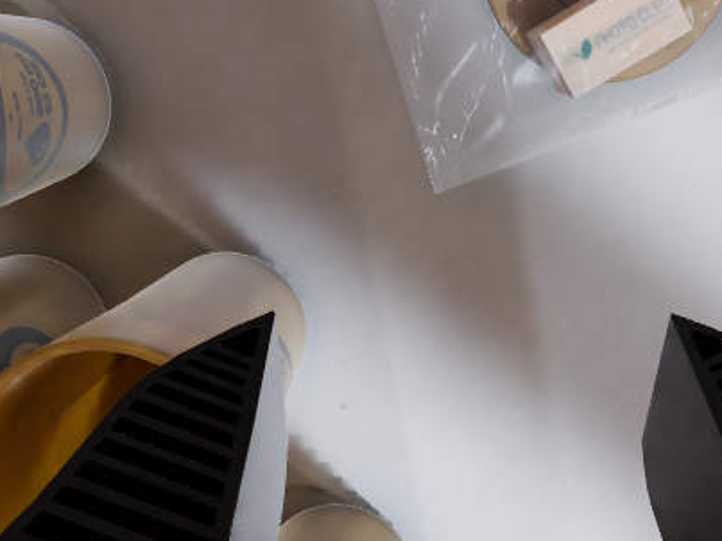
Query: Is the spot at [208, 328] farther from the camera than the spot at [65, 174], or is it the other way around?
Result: the spot at [65, 174]
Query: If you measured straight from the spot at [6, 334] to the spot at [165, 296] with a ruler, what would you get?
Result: 5.0 cm
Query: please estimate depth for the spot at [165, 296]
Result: 26.9 cm
